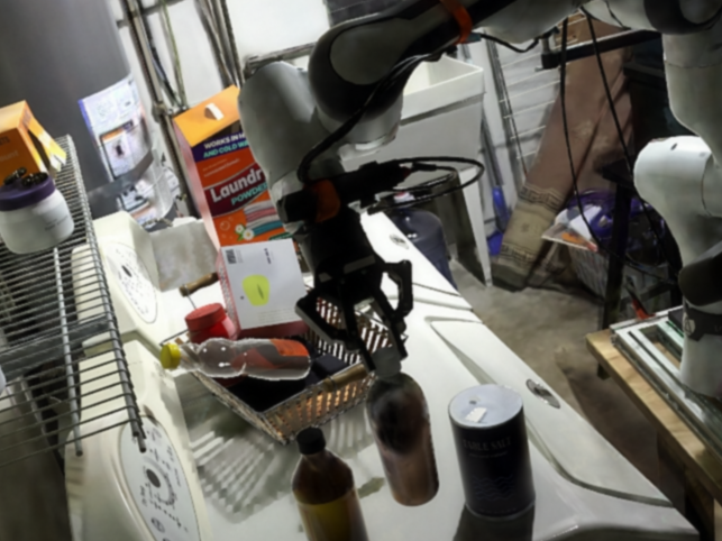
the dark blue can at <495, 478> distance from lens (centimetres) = 100
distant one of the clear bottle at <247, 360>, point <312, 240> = clear bottle at <247, 360>
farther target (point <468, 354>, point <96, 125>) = point <96, 125>
